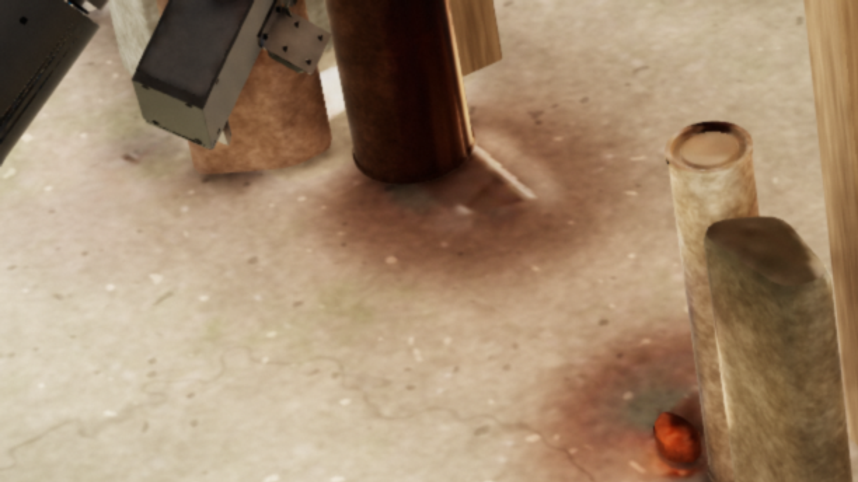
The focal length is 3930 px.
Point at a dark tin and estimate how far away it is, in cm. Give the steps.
Position in the image: (396, 105)
Edge pixels: (343, 96), (462, 75)
Apparent span = √((462 − 343)² + (96 − 75)²) = 121 px
Real span ≈ 9.6 cm
Distance = focal length × real span ÷ apparent span = 3930 × 9.6 ÷ 121 = 311.8 cm
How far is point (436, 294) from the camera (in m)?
3.024
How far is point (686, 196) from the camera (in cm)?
264.3
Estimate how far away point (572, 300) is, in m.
2.996
